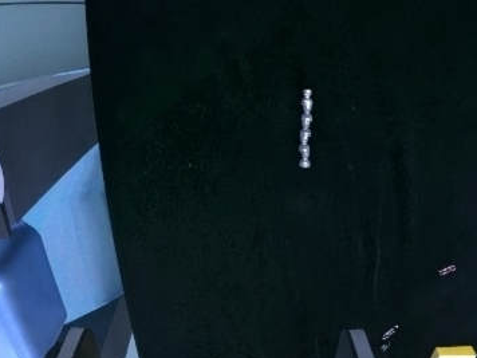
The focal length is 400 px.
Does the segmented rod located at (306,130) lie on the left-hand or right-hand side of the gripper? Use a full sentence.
The segmented rod located at (306,130) is positioned to the gripper's right.
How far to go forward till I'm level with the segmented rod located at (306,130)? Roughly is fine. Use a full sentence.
The remaining forward travel before the fingers are even with the segmented rod located at (306,130) is 28 centimetres.
